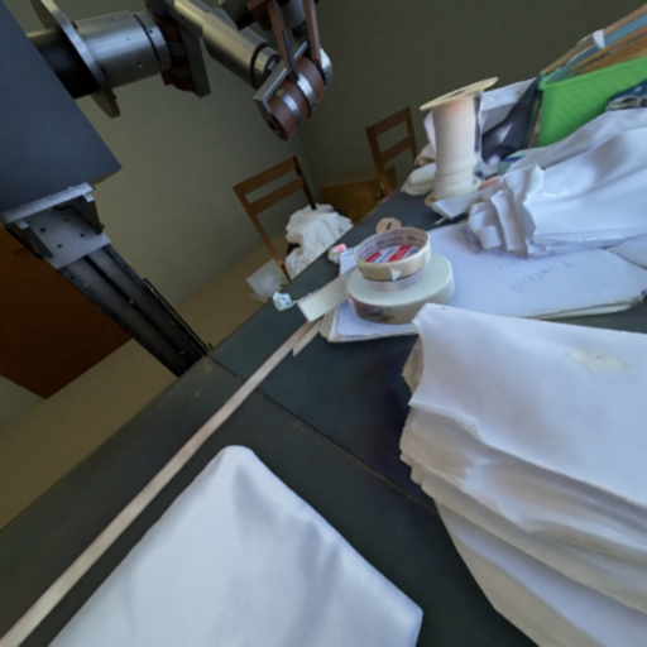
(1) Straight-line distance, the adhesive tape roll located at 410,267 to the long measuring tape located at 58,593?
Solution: Close to 40.1 cm.
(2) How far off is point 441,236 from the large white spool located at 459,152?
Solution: Somewhere around 19.4 cm.
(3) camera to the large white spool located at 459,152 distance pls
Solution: Around 44.5 cm.
